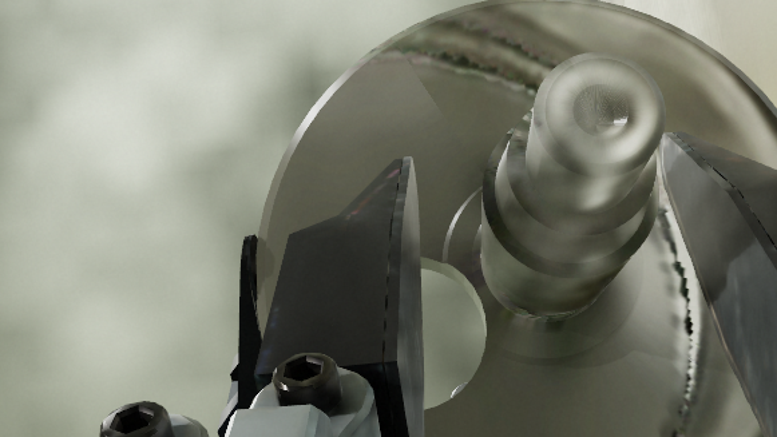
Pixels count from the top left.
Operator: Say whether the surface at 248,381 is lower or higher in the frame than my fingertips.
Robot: lower
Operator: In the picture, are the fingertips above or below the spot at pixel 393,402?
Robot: above
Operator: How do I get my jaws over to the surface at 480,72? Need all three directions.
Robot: 6 mm to the left, 1 mm up, 37 mm forward
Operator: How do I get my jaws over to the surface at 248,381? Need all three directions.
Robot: 47 mm to the left, 47 mm down, 13 mm forward
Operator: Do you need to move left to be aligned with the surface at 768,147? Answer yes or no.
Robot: no
